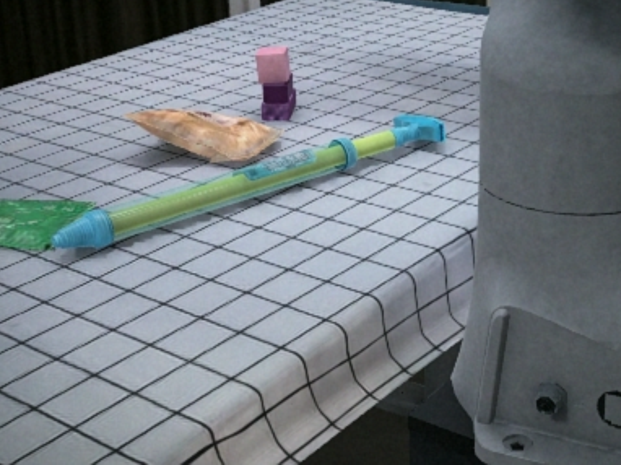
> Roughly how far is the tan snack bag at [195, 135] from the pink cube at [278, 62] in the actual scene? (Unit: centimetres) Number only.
16.4
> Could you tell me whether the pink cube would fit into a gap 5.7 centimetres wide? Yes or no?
yes
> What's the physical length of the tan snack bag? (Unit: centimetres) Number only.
12.8
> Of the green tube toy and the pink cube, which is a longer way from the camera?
pink cube
